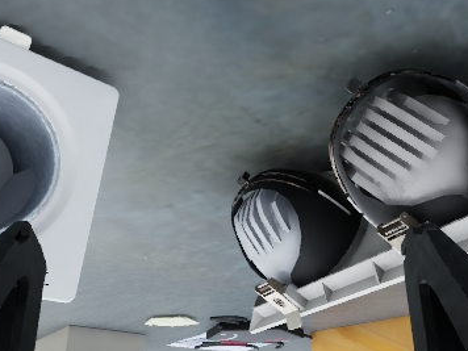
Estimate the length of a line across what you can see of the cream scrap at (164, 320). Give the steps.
Actual span ≈ 7.8 cm
Edge pixels: (148, 320), (192, 320)
Span in the image = 192 - 148 = 44 px
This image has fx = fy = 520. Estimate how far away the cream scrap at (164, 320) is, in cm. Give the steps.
Distance = focal length * actual span / span in the image = 520 * 7.8 / 44 = 92.2 cm
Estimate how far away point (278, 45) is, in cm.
30.8
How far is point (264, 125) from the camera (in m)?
0.384
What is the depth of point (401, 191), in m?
0.287
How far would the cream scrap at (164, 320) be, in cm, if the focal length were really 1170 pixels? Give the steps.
Distance = focal length * actual span / span in the image = 1170 * 7.8 / 44 = 207.4 cm
